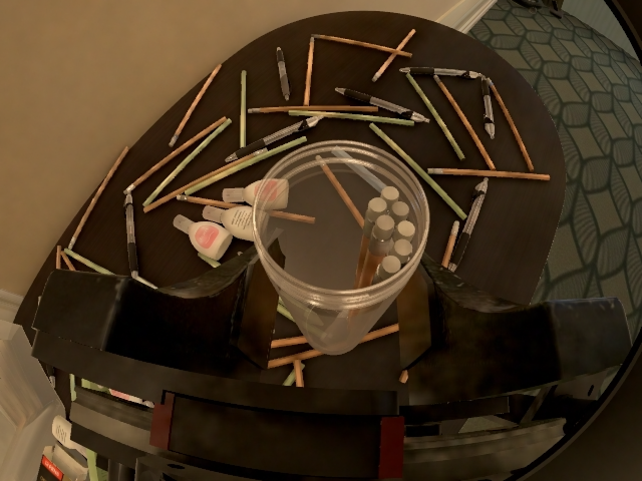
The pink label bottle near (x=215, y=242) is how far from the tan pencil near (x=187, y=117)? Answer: 0.234 m
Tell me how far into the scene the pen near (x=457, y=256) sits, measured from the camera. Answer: 0.311 m
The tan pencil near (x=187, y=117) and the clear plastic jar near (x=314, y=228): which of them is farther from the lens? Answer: the tan pencil
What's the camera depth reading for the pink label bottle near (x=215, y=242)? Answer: 0.328 m
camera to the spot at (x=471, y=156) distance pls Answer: 0.367 m
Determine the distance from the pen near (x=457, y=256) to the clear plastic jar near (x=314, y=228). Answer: 0.216 m
